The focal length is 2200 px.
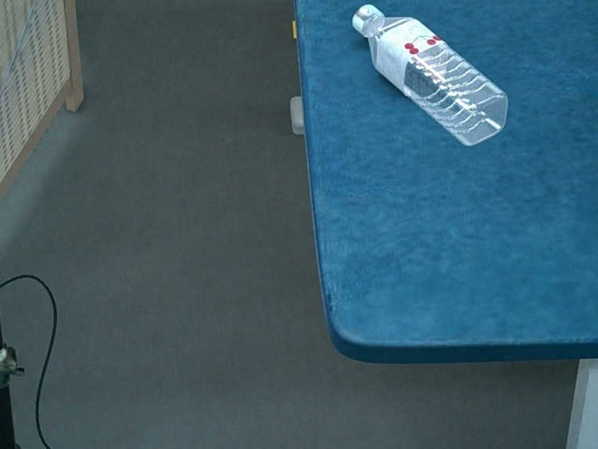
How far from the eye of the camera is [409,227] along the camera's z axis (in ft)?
7.662

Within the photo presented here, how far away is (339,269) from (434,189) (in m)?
0.159

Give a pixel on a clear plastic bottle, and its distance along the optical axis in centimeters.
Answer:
(399, 39), 246.6 centimeters

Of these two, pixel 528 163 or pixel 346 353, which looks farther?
pixel 528 163

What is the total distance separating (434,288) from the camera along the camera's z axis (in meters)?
2.271

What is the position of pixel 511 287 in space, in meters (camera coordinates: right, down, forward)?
(0.220, 0.065, 2.275)

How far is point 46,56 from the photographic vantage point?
134.59 inches

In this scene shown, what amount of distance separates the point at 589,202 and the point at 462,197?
0.136 m

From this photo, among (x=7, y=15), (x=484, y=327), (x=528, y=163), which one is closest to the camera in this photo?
(x=484, y=327)

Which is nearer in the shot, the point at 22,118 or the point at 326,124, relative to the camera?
the point at 326,124

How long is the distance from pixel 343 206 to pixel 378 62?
21.7cm

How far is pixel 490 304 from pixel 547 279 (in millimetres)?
72

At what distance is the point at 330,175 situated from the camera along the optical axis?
239.1cm

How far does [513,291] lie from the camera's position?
2.271m

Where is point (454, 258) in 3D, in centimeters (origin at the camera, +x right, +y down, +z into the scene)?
(16.2, 3.5, 230.3)

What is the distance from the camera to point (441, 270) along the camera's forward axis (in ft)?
7.513

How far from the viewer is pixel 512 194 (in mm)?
2375

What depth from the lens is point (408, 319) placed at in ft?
7.350
